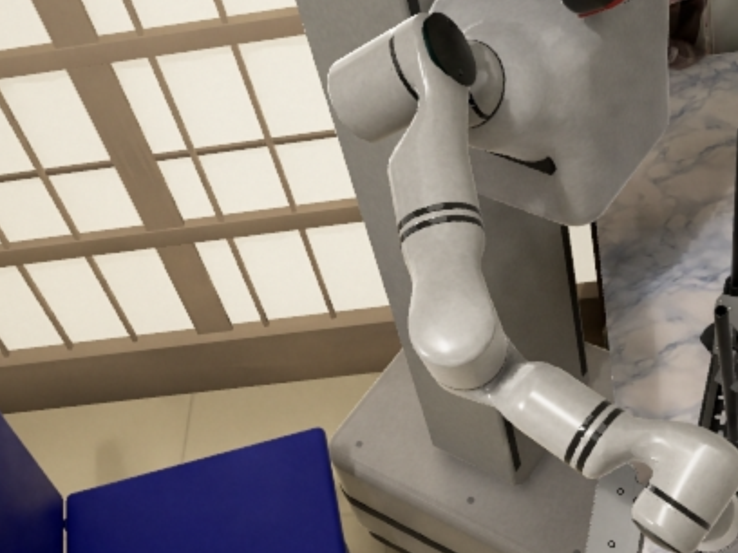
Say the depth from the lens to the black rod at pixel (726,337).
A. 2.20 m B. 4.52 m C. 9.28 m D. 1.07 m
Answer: D.
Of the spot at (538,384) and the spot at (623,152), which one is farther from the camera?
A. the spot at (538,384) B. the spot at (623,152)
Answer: B.
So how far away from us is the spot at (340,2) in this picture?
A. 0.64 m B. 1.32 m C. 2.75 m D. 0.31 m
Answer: B.
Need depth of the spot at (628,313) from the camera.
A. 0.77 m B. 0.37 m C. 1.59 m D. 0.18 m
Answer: C.
